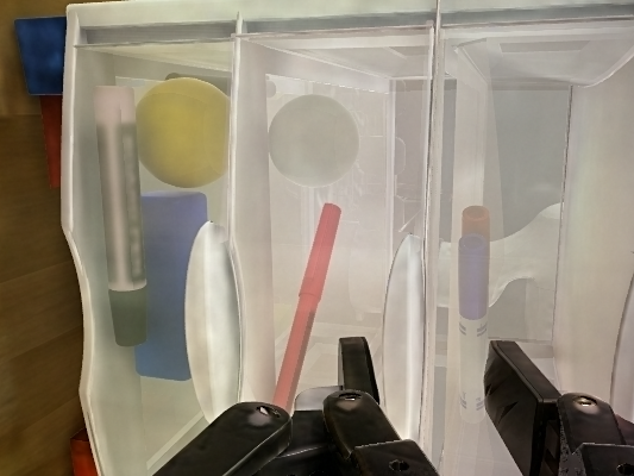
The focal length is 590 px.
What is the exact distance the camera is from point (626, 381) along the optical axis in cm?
19.0

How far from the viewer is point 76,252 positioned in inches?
10.63

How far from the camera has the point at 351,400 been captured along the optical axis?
12.1 centimetres

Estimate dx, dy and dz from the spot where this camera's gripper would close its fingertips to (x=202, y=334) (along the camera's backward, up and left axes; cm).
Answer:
(-7.0, -0.1, 7.6)

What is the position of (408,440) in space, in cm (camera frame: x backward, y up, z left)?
(-10.2, -3.5, -1.6)

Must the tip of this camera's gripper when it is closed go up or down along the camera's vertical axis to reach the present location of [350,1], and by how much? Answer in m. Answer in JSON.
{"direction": "up", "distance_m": 0.127}

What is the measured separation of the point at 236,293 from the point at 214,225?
33 millimetres

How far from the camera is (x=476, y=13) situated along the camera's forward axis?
0.696 feet

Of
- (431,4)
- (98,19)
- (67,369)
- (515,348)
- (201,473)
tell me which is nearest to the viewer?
(201,473)

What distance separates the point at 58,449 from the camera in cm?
34.8

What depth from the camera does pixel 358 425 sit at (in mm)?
113

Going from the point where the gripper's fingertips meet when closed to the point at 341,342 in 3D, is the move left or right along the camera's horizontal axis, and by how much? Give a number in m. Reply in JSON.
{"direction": "left", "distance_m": 0.023}

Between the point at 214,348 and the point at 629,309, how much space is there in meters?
0.155

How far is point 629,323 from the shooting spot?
0.187 m

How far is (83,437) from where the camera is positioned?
35.4 cm

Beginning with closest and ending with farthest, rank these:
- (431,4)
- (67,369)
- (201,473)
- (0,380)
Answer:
1. (201,473)
2. (431,4)
3. (0,380)
4. (67,369)

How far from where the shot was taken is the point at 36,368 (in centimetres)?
32.8

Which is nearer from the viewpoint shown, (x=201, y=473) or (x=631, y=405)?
(x=201, y=473)

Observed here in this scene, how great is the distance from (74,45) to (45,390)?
0.627 ft

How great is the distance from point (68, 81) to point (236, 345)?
0.448ft

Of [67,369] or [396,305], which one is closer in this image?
[396,305]

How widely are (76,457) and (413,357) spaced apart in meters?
0.241

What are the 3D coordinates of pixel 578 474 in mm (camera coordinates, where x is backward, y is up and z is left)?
(-101, -41, -46)

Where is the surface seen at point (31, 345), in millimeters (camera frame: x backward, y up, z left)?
(-324, -58, 154)

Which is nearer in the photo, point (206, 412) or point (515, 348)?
point (515, 348)

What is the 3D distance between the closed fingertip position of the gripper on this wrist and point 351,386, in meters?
0.039
